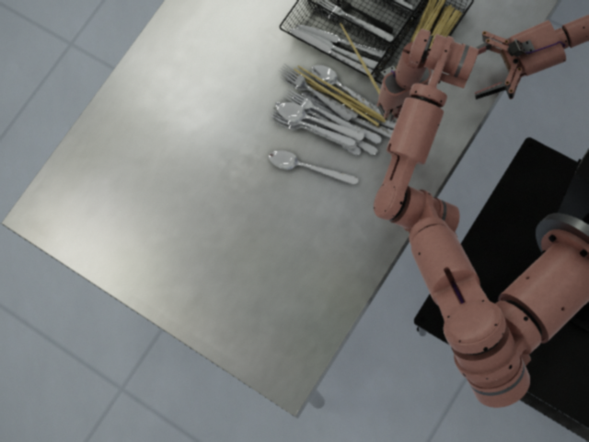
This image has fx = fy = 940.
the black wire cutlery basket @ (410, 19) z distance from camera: 2.0 m
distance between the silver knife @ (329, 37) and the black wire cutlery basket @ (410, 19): 0.2 m
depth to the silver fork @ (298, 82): 2.0 m
